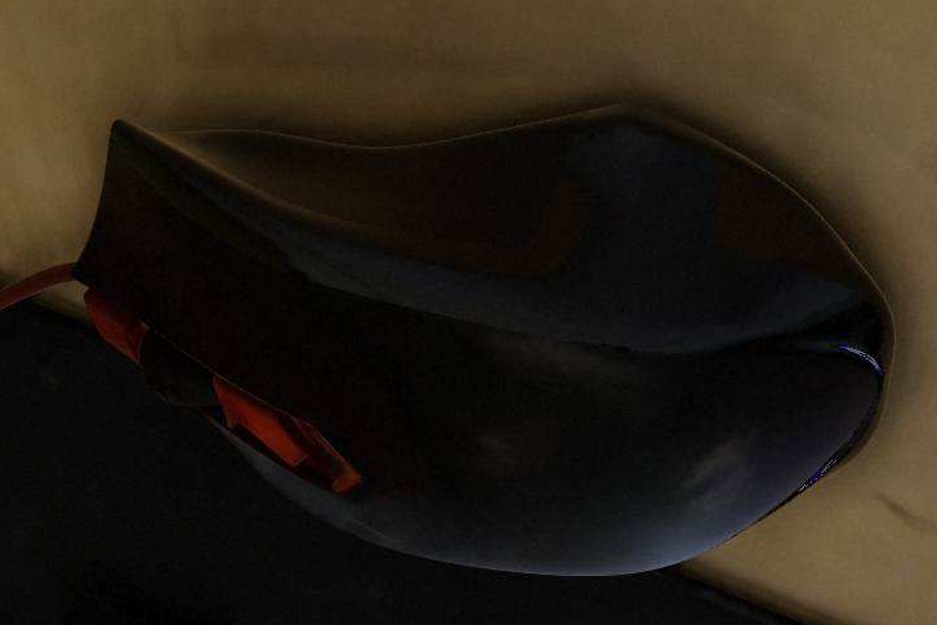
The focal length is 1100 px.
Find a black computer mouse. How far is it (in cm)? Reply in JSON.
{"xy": [427, 321], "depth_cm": 12.8}
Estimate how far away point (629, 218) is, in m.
0.128
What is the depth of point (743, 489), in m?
0.137
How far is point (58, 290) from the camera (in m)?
0.209
